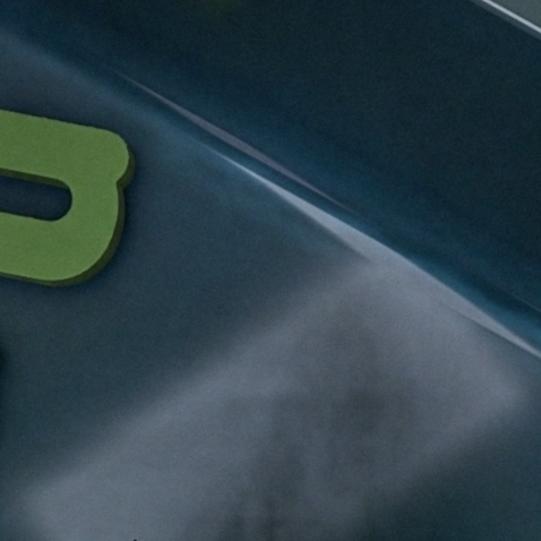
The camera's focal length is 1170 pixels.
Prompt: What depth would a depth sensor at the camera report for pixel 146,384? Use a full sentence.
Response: The camera sees pixel 146,384 at a depth of 6.9 inches.

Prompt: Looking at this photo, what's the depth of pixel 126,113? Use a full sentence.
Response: Pixel 126,113 appears at a camera distance of 7.2 inches.

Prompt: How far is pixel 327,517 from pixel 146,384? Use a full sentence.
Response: The distance from pixel 327,517 to pixel 146,384 is 1.3 inches.

